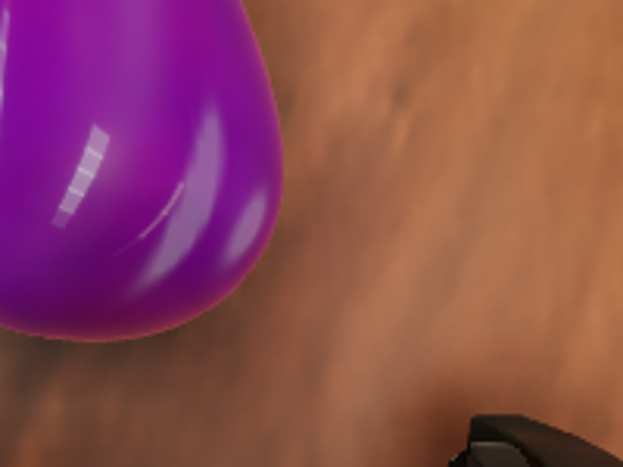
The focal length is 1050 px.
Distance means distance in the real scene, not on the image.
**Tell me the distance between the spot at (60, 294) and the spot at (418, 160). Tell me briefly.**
4.5 cm or so.

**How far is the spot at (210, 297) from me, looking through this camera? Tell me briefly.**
The depth is 10.2 cm.

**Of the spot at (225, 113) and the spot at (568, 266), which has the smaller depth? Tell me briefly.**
That would be the spot at (225, 113).

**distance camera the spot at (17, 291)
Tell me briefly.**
About 9.3 cm.

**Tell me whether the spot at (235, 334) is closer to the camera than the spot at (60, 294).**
no

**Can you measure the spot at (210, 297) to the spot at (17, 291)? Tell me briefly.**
Close to 1.9 cm.

